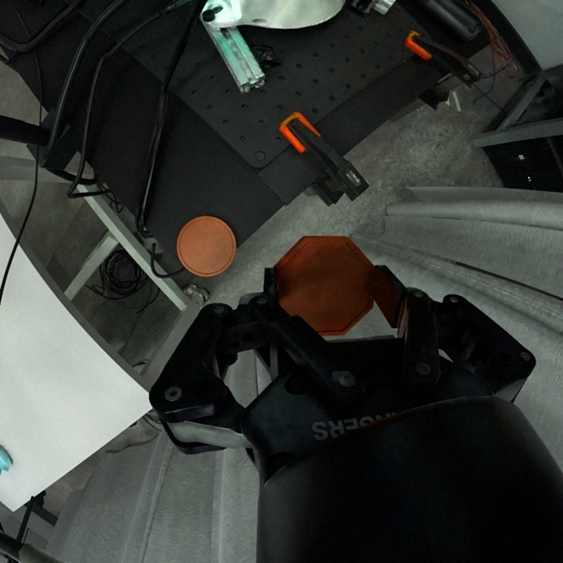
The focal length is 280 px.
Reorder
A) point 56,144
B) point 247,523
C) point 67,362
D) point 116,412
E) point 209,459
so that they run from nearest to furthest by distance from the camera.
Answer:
point 56,144 < point 247,523 < point 67,362 < point 116,412 < point 209,459

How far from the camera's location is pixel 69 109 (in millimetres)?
231

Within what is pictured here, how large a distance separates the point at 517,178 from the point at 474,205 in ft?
2.949

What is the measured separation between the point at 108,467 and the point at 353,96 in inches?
80.26

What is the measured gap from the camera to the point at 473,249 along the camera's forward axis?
23.82 inches

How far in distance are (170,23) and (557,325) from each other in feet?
1.978

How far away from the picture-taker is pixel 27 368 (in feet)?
1.409

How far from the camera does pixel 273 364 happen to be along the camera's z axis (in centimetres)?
10.7

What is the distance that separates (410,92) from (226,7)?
0.758 ft

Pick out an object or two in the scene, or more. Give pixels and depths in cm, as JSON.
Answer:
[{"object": "desk clamp", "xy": [458, 65], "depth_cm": 21.8}, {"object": "black cable", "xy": [76, 69], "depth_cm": 18.4}, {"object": "black cylinder", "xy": [469, 29], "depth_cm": 20.4}, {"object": "orange disc", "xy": [196, 242], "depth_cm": 29.0}]

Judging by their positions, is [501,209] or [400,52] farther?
[501,209]

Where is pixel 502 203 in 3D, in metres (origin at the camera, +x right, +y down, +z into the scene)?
(0.506, -0.178, 0.481)

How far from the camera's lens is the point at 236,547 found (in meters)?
0.320

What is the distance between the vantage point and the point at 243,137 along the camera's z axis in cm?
25.7

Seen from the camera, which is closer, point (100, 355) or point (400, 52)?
point (400, 52)

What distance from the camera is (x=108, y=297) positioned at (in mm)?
1140

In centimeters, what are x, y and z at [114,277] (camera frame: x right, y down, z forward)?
(-74.9, -1.6, 110.1)

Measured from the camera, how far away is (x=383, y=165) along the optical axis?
1.095 m
